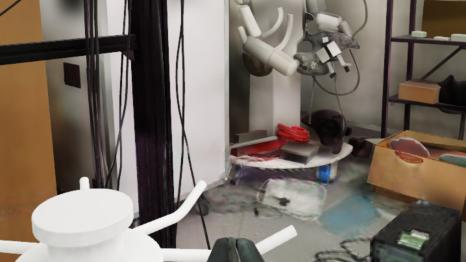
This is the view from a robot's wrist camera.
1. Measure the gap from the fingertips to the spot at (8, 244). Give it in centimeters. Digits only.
7.9
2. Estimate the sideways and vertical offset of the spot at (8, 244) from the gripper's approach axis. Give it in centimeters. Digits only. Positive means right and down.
-6.3, 2.8
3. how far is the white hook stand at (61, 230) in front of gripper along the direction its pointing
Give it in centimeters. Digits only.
1.7
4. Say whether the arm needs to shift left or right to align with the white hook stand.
left
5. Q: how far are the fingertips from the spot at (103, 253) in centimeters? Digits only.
3.9
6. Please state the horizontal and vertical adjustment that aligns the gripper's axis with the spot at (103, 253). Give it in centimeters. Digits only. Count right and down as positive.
-3.0, 1.4
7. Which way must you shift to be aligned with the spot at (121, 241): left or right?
left
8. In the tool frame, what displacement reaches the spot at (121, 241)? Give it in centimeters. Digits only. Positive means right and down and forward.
-2.7, 1.6, 2.6
